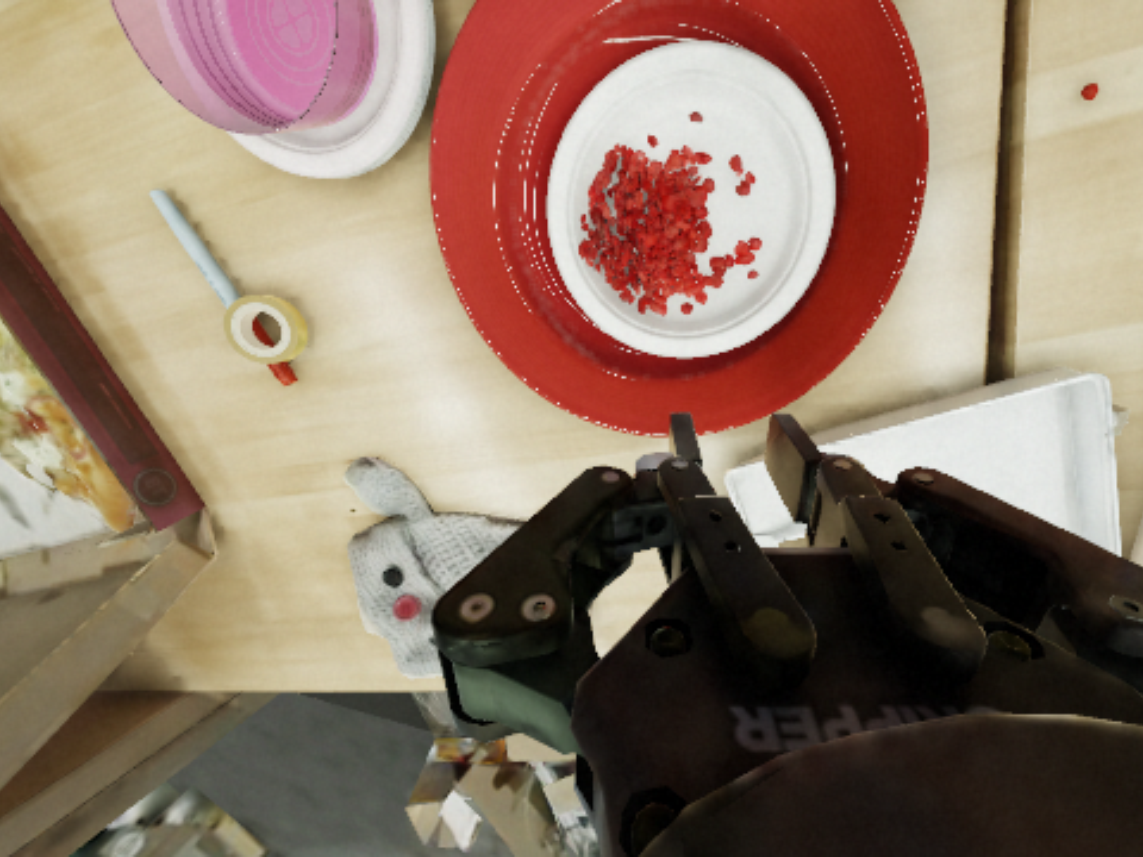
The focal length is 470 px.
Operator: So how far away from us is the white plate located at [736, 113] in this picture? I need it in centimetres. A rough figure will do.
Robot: 24 centimetres, roughly.
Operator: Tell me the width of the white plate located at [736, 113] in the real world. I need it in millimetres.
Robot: The white plate located at [736, 113]: about 152 millimetres.
